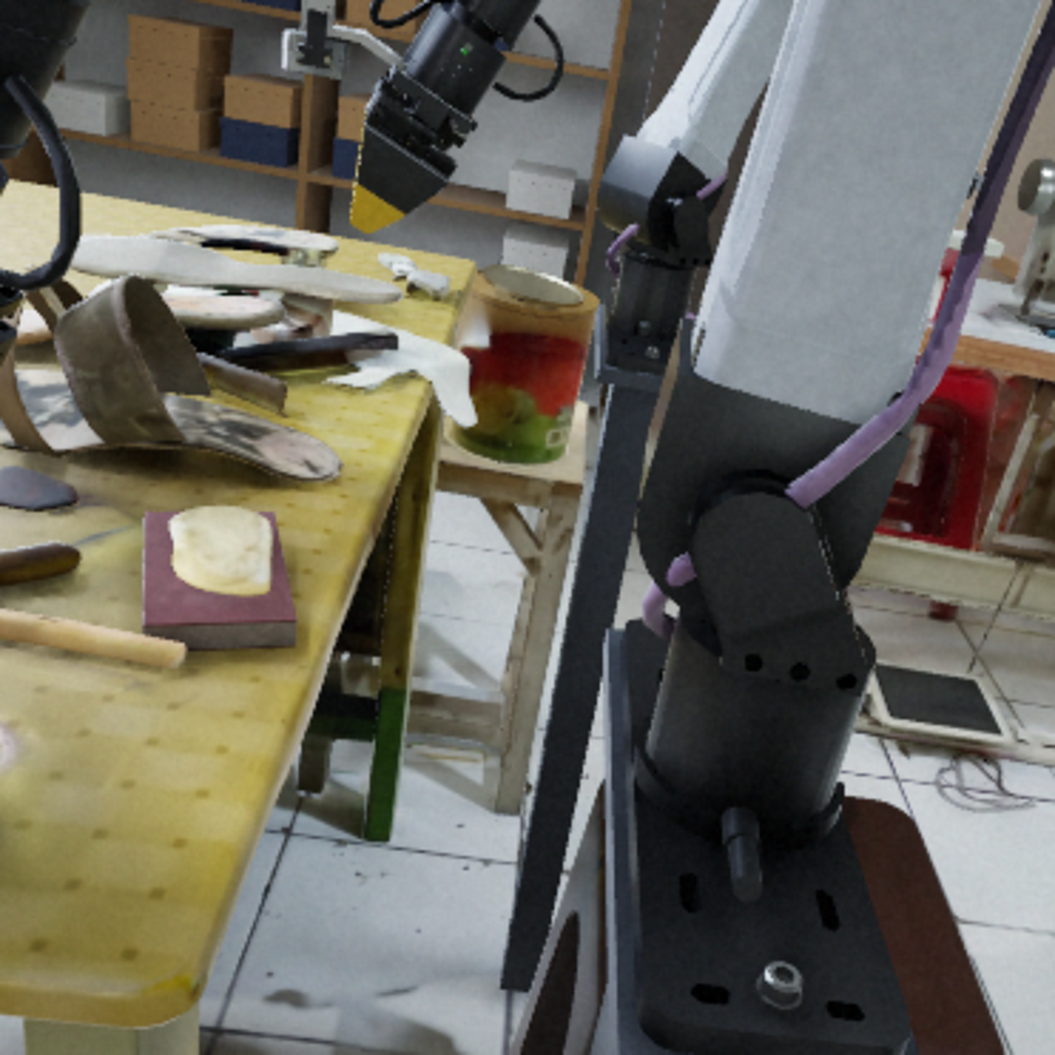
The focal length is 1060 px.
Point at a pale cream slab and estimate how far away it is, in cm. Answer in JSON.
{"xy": [223, 547], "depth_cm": 45.9}
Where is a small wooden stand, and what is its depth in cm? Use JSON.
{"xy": [490, 712], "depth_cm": 157.2}
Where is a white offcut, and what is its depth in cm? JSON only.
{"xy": [459, 405], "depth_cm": 80.1}
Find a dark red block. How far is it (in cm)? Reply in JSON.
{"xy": [234, 629], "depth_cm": 41.6}
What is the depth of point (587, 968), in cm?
73.0
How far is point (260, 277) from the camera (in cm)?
76.9
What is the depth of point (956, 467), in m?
2.19
